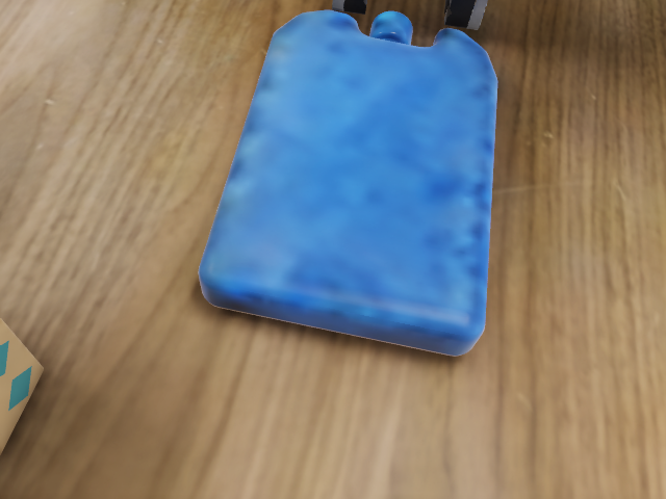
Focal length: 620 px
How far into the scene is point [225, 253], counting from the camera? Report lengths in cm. Somewhere near 18.7 cm.
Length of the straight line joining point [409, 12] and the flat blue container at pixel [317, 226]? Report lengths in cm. ~14.3 cm
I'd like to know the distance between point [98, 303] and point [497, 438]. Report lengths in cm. They're about 13.1 cm apart.
